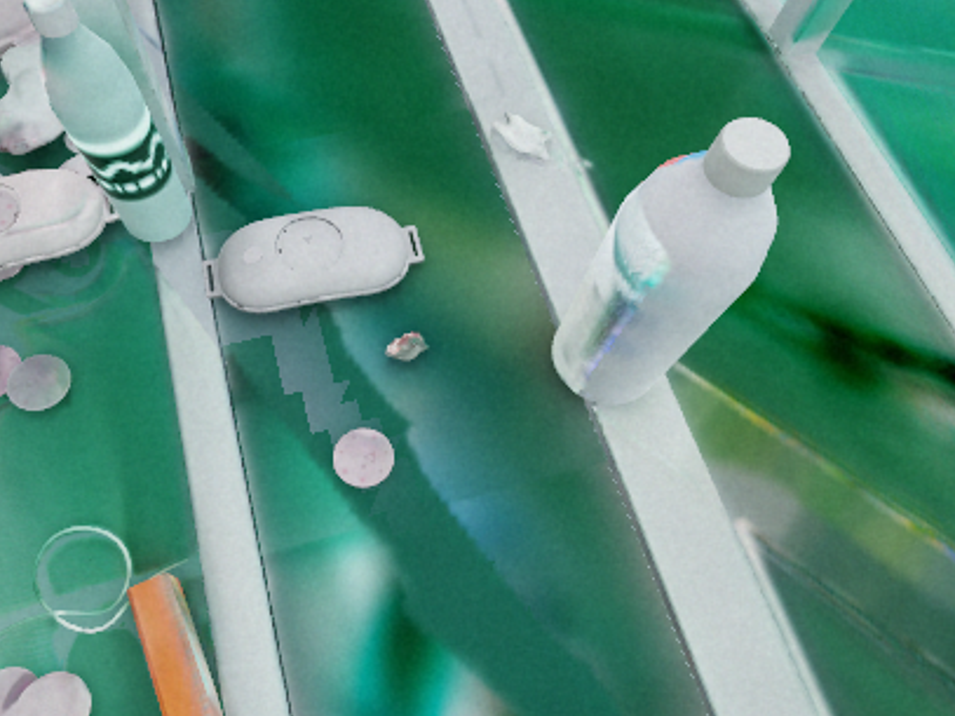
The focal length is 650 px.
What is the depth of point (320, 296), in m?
0.571
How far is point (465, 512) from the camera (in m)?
0.523
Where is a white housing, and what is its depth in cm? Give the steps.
Location: (266, 280)
Edge pixels: (303, 211), (319, 302)
Apparent size = √((319 − 303)² + (302 − 211)²) = 92 px
True size ≈ 8.7 cm
Distance from the camera = focal length × true size / apparent size = 650 × 8.7 / 92 = 61.5 cm
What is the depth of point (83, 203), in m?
0.574
